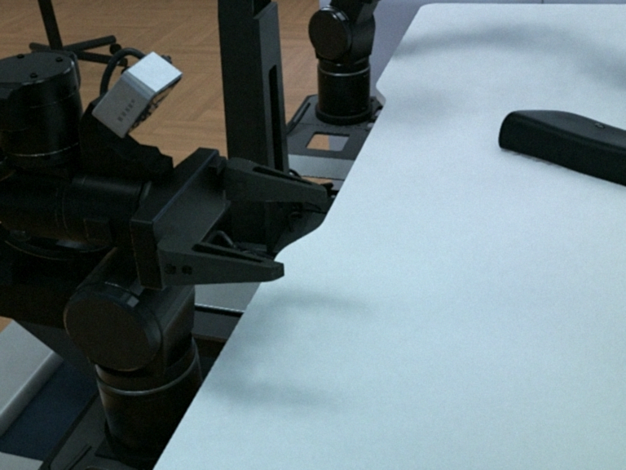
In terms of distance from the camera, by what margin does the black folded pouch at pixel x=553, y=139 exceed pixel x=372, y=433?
27.3 centimetres
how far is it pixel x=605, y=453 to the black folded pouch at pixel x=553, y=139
38.3 centimetres
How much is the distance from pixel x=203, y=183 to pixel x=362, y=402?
18.4 centimetres
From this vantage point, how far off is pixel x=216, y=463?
47.0 centimetres
